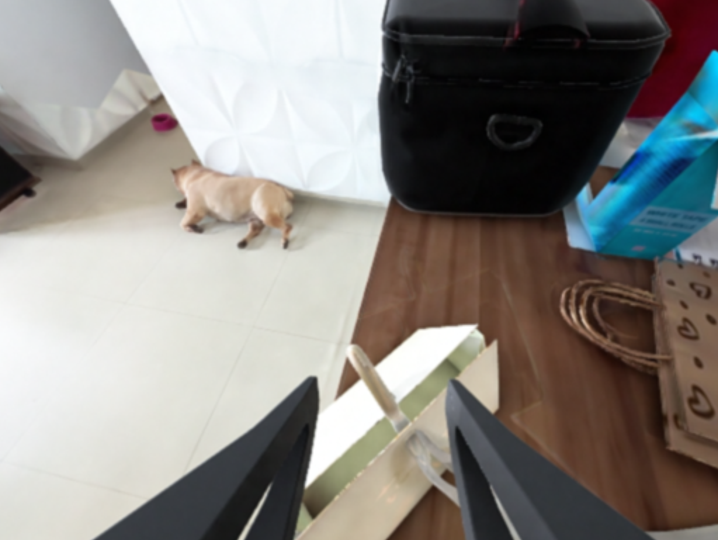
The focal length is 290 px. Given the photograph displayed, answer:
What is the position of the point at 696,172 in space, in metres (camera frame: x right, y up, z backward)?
(0.234, 0.067, -0.181)

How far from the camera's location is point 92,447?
3.335ft

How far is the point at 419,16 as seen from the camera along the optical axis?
194 millimetres

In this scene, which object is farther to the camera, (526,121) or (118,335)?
(118,335)

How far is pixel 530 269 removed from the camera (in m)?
0.249

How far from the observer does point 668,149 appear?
19.8 centimetres

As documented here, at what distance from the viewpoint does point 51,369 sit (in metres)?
1.194

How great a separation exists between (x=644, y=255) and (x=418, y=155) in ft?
0.741

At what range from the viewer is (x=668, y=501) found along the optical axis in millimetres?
149

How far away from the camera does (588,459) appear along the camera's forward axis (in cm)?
16.4

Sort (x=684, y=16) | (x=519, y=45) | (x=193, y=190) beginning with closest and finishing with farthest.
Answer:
(x=519, y=45) < (x=684, y=16) < (x=193, y=190)

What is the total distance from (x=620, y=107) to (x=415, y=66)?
158mm

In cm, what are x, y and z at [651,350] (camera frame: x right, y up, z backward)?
(22.4, -6.2, -19.8)

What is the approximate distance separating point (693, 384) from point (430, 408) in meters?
0.188

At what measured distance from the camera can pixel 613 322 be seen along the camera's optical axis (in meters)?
0.213

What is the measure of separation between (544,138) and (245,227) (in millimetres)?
1542

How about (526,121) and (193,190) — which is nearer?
(526,121)
